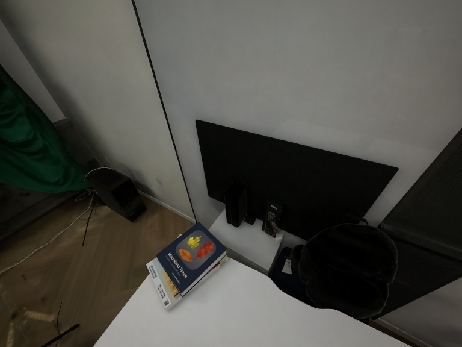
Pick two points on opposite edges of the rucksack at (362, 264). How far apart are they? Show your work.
Actual size ≈ 39.9 cm
Edges: (308, 296), (395, 245)
Apparent size = √((395 − 308)² + (296 − 245)²) = 101 px
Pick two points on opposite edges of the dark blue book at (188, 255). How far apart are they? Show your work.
Actual size ≈ 20.5 cm
Edges: (174, 240), (206, 274)
Apparent size = √((206 − 174)² + (274 − 240)²) = 47 px
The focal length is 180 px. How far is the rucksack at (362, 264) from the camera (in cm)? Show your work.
Depth = focal length × actual size / apparent size = 180 × 39.9 / 101 = 71.1 cm
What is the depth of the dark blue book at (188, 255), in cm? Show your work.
Depth = focal length × actual size / apparent size = 180 × 20.5 / 47 = 78.5 cm
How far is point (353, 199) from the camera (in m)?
0.75
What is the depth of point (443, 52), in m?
0.42
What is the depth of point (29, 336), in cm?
121.0
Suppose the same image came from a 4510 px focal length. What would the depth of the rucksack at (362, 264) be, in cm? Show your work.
Depth = focal length × actual size / apparent size = 4510 × 39.9 / 101 = 1781.7 cm
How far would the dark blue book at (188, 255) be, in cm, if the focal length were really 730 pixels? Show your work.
Depth = focal length × actual size / apparent size = 730 × 20.5 / 47 = 318.4 cm
